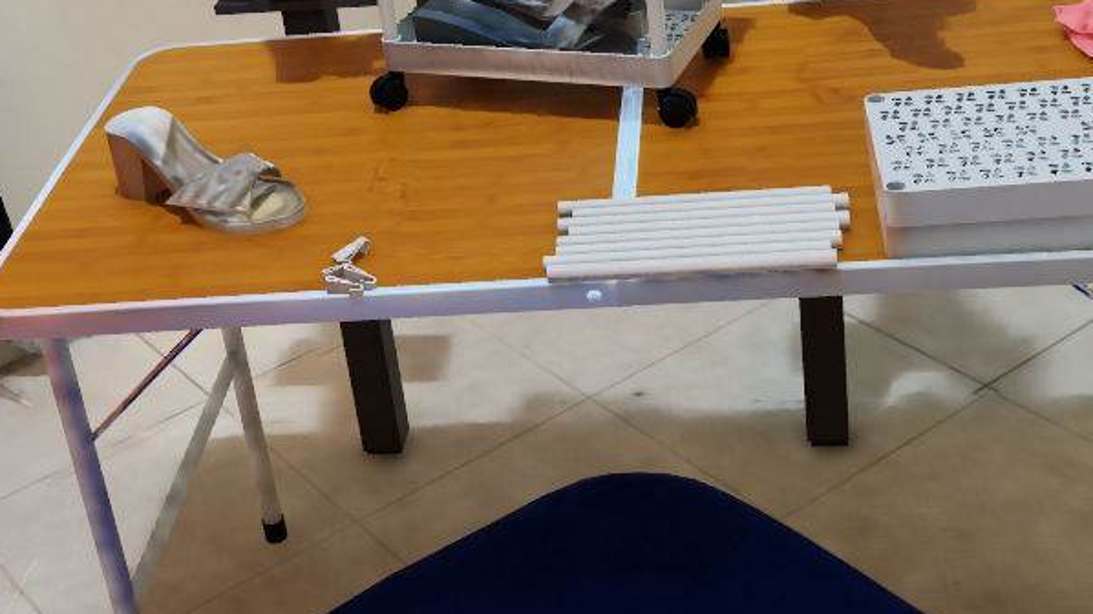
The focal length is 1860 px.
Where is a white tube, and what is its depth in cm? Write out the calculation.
Location: (604, 220)
Opposite edges: (557, 227), (833, 202)
Apparent span = √((833 − 557)² + (227 − 202)²) = 277 px
True span ≈ 24.9 cm
Depth = focal length × true span / apparent span = 1860 × 24.9 / 277 = 167.2 cm
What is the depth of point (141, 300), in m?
1.690
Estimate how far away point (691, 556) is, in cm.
191.8
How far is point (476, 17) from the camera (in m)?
1.961
